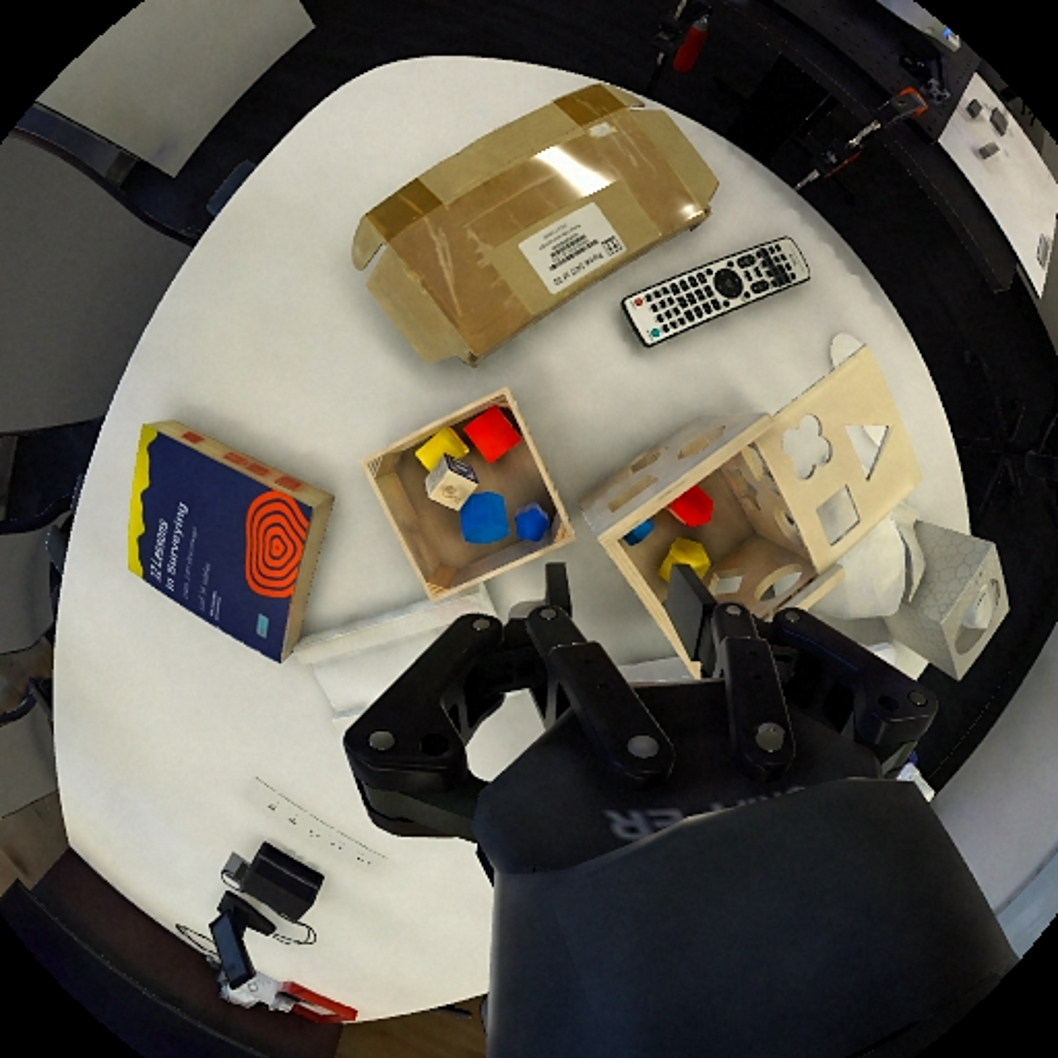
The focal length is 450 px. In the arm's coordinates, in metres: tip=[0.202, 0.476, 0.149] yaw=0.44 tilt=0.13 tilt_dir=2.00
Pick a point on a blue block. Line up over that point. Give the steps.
Blue block: at (490, 509)
Where the gripper would land: (569, 494)
Error right in the picture ≈ -0.066 m
Error up in the picture ≈ -0.006 m
Picture right, in the arm's axes = (cos(yaw), sin(yaw)) = (cos(0.44), sin(0.44)) = (0.905, 0.426)
Picture up, in the arm's axes = (-sin(yaw), cos(yaw)) = (-0.426, 0.905)
Move = error right · picture right + error up · picture up = -0.066 · (0.905, 0.426) + (-0.006) · (-0.426, 0.905) = (-0.057, -0.034) m
Goal = tip + move = (0.202, 0.476) + (-0.057, -0.034) = (0.145, 0.442) m
Length of the move = √((-0.057)² + (-0.034)²) = 0.066 m
Lined up already (within 0.02 m)? 0.066 ≥ 0.02, so no
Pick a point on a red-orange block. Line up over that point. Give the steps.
Red-orange block: at (488, 437)
Where the gripper would land: (569, 494)
Error right in the picture ≈ -0.071 m
Error up in the picture ≈ 0.051 m
Picture right, in the arm's axes = (cos(yaw), sin(yaw)) = (cos(0.44), sin(0.44)) = (0.905, 0.426)
Picture up, in the arm's axes = (-sin(yaw), cos(yaw)) = (-0.426, 0.905)
Move = error right · picture right + error up · picture up = -0.071 · (0.905, 0.426) + 0.051 · (-0.426, 0.905) = (-0.086, 0.016) m
Goal = tip + move = (0.202, 0.476) + (-0.086, 0.016) = (0.116, 0.492) m
Length of the move = √((-0.086)² + 0.016²) = 0.087 m
Lined up already (within 0.02 m)? 0.087 ≥ 0.02, so no
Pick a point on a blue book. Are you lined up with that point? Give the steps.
Blue book: at (220, 496)
Where the gripper would land: (569, 494)
Error right in the picture ≈ -0.333 m
Error up in the picture ≈ 0.006 m
Picture right, in the arm's axes = (cos(yaw), sin(yaw)) = (cos(0.44), sin(0.44)) = (0.905, 0.426)
Picture up, in the arm's axes = (-sin(yaw), cos(yaw)) = (-0.426, 0.905)
Move = error right · picture right + error up · picture up = -0.333 · (0.905, 0.426) + 0.006 · (-0.426, 0.905) = (-0.304, -0.136) m
Goal = tip + move = (0.202, 0.476) + (-0.304, -0.136) = (-0.102, 0.340) m
Length of the move = √((-0.304)² + (-0.136)²) = 0.333 m
Lined up (within 0.02 m)? 0.333 ≥ 0.02, so no
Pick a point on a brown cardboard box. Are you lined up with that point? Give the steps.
Brown cardboard box: at (521, 230)
Where the gripper would land: (569, 494)
Error right in the picture ≈ -0.043 m
Error up in the picture ≈ 0.220 m
Picture right, in the arm's axes = (cos(yaw), sin(yaw)) = (cos(0.44), sin(0.44)) = (0.905, 0.426)
Picture up, in the arm's axes = (-sin(yaw), cos(yaw)) = (-0.426, 0.905)
Move = error right · picture right + error up · picture up = -0.043 · (0.905, 0.426) + 0.220 · (-0.426, 0.905) = (-0.133, 0.181) m
Goal = tip + move = (0.202, 0.476) + (-0.133, 0.181) = (0.069, 0.657) m
Length of the move = √((-0.133)² + 0.181²) = 0.225 m
Lined up (within 0.02 m)? 0.225 ≥ 0.02, so no
